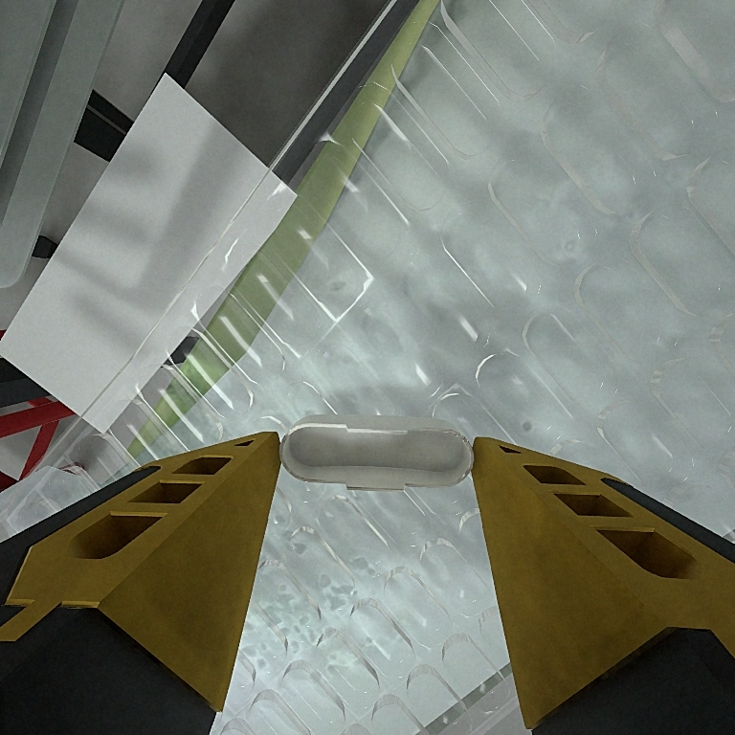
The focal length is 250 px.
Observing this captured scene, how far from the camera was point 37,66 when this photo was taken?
98 millimetres

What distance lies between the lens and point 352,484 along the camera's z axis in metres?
0.089

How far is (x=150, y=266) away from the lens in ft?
0.573

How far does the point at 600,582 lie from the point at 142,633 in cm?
7.0

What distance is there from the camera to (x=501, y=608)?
0.069 m

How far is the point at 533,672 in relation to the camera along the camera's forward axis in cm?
5.4

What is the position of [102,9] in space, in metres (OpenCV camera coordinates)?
(-0.103, -0.140, 0.098)

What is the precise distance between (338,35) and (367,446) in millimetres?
827

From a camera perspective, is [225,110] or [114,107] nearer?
[114,107]

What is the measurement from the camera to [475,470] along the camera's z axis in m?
0.090

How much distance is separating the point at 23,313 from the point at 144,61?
737mm

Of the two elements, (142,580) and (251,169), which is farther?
(251,169)

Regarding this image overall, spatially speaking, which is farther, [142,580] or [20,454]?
[20,454]

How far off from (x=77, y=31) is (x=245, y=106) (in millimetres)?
644

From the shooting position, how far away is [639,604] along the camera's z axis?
3.3 cm

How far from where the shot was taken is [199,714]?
0.053 metres

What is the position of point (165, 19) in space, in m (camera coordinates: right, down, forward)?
(-0.418, -0.719, 0.516)
